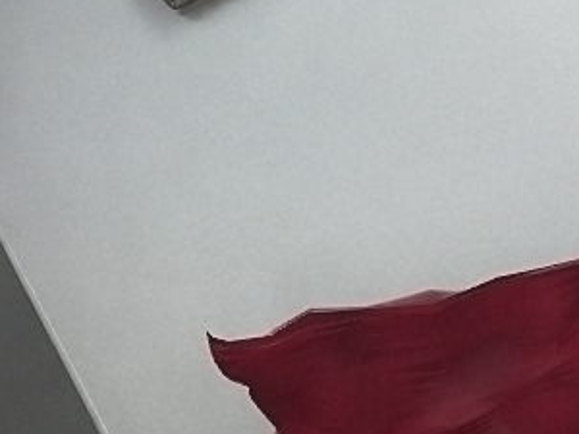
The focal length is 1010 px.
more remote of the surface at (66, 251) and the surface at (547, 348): The surface at (66, 251)
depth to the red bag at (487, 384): 10 inches
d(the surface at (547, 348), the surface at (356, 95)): 8 inches
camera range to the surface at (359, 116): 16 inches
